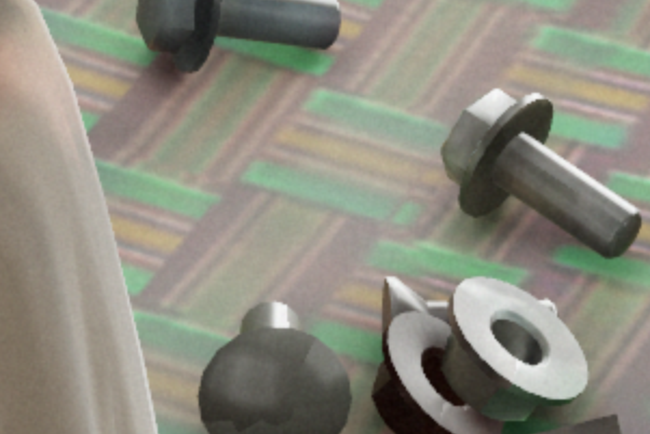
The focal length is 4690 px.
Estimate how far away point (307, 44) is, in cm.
86.6
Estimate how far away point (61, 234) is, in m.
0.51
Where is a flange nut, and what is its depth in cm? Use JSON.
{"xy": [491, 363], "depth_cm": 76.3}
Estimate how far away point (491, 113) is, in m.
0.82
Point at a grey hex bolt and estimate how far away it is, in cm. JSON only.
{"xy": [489, 167], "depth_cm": 82.1}
